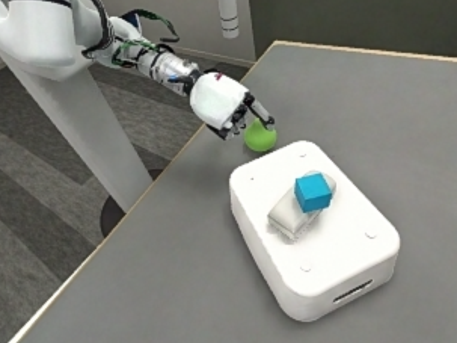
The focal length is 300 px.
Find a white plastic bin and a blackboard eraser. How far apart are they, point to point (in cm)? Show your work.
White plastic bin: at (349, 228), depth ≈ 44.6 cm
Blackboard eraser: at (293, 228), depth ≈ 42.9 cm
Difference across the image ≈ 8.7 cm
Depth difference = 44.6 - 42.9 = 1.7 cm
Total distance = √(difference across the image² + depth difference²) = √(8.7² + 1.7²) = 8.9 cm
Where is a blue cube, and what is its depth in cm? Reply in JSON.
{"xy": [314, 198], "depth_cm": 41.3}
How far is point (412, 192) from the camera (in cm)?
56.8
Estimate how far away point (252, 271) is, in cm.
52.2
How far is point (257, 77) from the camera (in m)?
0.92
